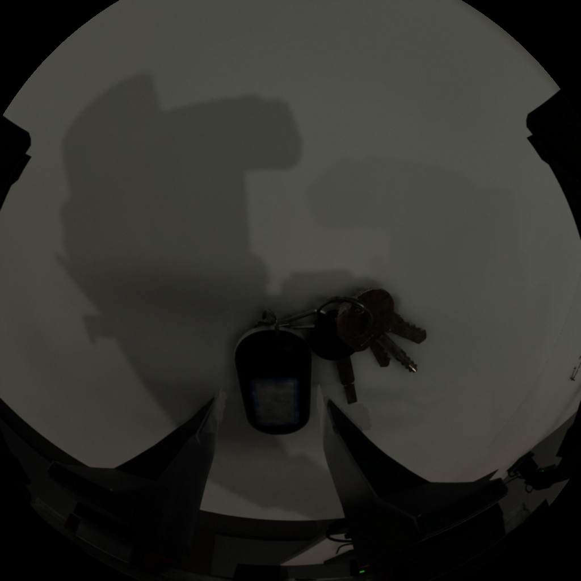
how far between the spot at pixel [93, 335] and the spot at pixel [328, 273]
(in millimeters) Digits only.
143

Could you estimate how far the spot at pixel [280, 383] is from the camera, in millimeters? Digits only.
102

What's the camera depth reading for the spot at pixel [93, 335], in millimeters? Digits only.
106

Using depth, how far is the spot at pixel [349, 323] from the spot at pixel [501, 220], in millimeters? Digits only.
114

Less than 50 millimeters from the camera: is that where the spot at pixel [501, 220] is? (Y/N)
N.

distance from camera to the spot at pixel [328, 273], in millimeters? Digits only.
100

